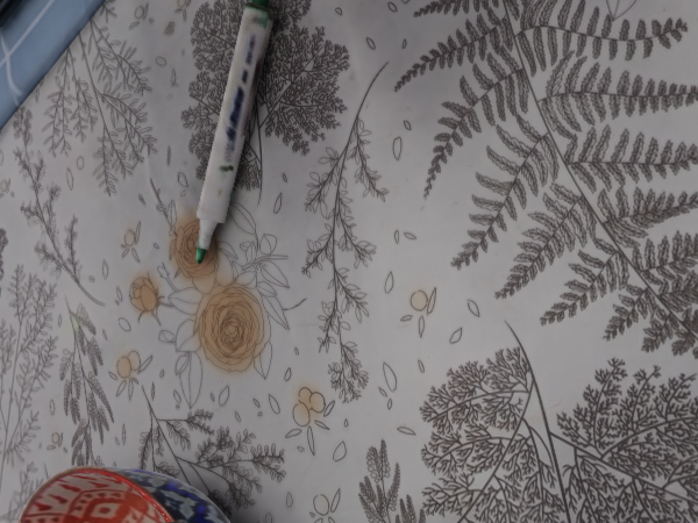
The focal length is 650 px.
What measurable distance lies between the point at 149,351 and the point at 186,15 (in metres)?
0.16

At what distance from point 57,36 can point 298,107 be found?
0.537 ft

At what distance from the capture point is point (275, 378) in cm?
27.7

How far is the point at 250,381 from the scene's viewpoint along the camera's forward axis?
284mm

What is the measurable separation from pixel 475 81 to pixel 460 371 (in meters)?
0.10

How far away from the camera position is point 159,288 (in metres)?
0.31

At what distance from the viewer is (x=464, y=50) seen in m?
0.24

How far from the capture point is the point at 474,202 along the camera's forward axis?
23.3 centimetres

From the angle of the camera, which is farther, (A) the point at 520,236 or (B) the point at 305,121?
(B) the point at 305,121

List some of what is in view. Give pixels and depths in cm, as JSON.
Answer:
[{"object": "white pen", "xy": [254, 55], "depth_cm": 27.5}, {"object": "fork", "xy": [5, 2], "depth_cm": 36.0}]

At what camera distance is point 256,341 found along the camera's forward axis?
28.2 centimetres

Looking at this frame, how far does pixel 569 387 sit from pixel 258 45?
0.601 feet

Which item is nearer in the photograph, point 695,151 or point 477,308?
point 695,151

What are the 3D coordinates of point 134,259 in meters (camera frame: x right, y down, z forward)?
(-0.105, -0.001, 0.322)

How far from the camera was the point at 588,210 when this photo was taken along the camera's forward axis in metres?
0.21

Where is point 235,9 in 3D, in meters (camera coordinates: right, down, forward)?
(-0.050, -0.112, 0.291)

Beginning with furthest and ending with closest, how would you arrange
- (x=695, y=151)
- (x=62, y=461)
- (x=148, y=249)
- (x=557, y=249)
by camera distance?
1. (x=62, y=461)
2. (x=148, y=249)
3. (x=557, y=249)
4. (x=695, y=151)

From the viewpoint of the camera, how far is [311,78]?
270 millimetres
